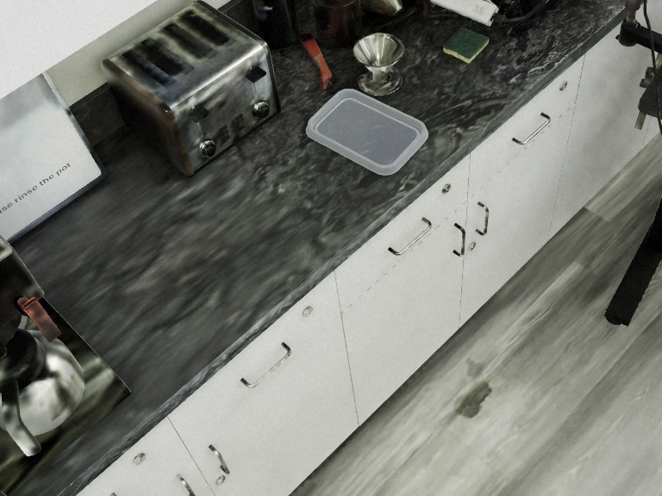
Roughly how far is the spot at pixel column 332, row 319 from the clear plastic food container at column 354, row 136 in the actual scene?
0.38 m
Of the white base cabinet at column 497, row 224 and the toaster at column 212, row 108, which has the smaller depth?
the toaster
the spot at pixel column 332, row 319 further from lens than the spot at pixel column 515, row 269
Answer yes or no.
no
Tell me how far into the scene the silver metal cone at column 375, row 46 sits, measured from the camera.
1.73 m
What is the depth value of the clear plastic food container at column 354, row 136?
1.67 m
